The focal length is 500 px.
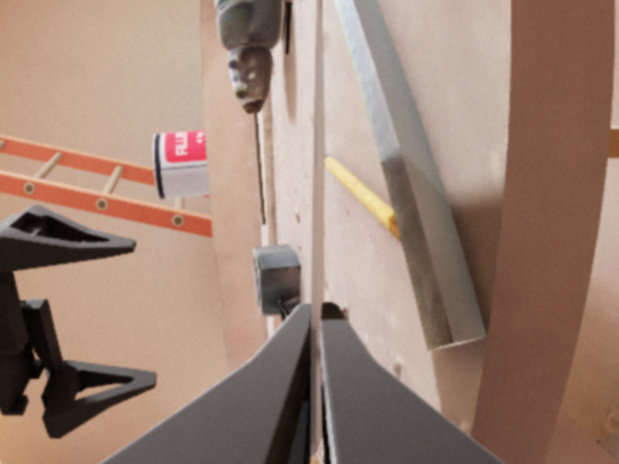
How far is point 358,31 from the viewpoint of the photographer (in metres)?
0.202

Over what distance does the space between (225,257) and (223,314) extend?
93mm

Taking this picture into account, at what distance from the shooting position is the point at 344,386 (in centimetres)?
6.2

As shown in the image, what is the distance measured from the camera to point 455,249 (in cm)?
15.6

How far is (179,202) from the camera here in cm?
158.2

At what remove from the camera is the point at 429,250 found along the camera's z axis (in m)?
0.154

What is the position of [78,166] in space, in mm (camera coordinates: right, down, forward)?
(-853, -241, 1696)

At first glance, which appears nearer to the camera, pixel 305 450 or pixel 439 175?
pixel 305 450

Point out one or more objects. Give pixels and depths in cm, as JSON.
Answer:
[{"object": "dark grey tape measure", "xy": [276, 283], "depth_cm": 48.0}, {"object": "orange ladder", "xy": [179, 219], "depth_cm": 148.1}, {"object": "metal ruler", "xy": [393, 141], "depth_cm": 17.6}, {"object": "yellow pencil", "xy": [358, 186], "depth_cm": 24.7}]

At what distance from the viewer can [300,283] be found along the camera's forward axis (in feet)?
1.594

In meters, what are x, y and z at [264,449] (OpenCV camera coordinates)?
(-0.005, 0.022, 0.047)

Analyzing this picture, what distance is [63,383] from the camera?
0.970 ft

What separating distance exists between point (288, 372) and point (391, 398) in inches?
0.62

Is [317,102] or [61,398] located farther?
[61,398]

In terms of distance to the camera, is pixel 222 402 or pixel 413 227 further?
pixel 413 227

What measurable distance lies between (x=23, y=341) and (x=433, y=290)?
23.7 centimetres

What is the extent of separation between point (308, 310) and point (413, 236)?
0.077 meters

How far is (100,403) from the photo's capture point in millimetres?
280
